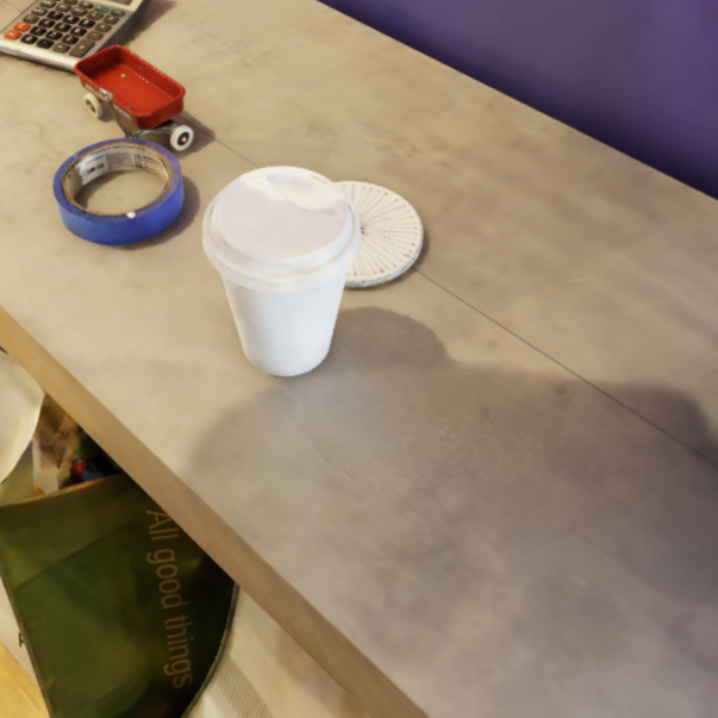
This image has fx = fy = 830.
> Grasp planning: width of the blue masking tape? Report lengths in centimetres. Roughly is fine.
Around 9cm, I'd say.
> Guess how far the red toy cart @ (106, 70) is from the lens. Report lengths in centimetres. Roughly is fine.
It's roughly 71cm from the lens.
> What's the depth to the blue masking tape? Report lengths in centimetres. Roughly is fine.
Depth: 64cm.
